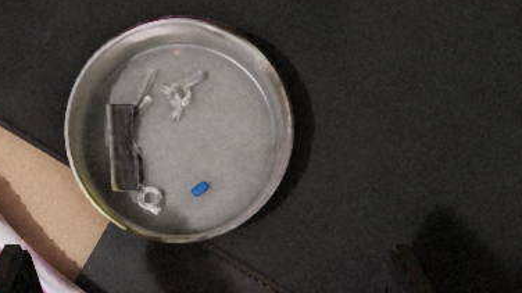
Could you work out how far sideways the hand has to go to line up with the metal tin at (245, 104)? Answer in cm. Something like 1.7 cm right.
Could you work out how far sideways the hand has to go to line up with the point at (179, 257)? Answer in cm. Something like 1.1 cm left.
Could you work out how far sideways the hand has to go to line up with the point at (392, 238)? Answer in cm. Something like 7.9 cm right.
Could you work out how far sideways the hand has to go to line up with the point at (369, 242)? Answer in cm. Something like 6.9 cm right.
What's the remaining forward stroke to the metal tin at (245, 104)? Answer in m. Roughly 0.088 m.
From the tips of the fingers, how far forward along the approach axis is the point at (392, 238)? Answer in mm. 49 mm more.
